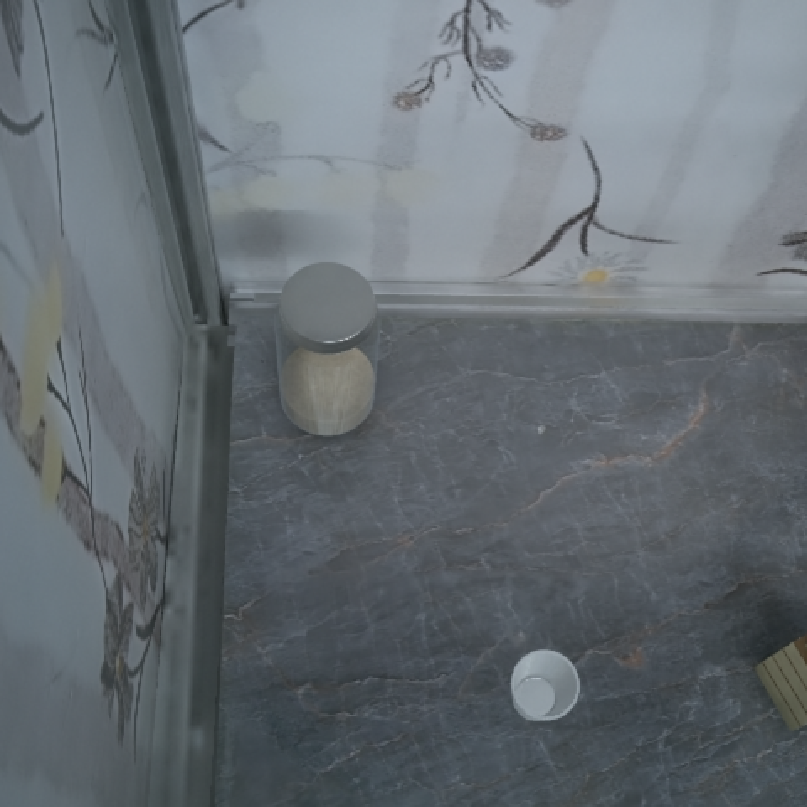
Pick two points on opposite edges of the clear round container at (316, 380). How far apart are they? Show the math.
Actual size ≈ 6.6 cm
Edges: (277, 369), (376, 369)
Size in pixels = 376 - 277 = 99 px
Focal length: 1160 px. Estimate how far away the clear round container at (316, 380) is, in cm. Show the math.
Distance from the camera = focal length × actual size / size in pixels = 1160 × 6.6 / 99 = 77.3 cm
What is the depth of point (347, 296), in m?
0.739
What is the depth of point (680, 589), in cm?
84.3
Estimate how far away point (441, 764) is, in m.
0.764
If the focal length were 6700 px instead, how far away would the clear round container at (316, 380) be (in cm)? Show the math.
Distance from the camera = focal length × actual size / size in pixels = 6700 × 6.6 / 99 = 446.7 cm
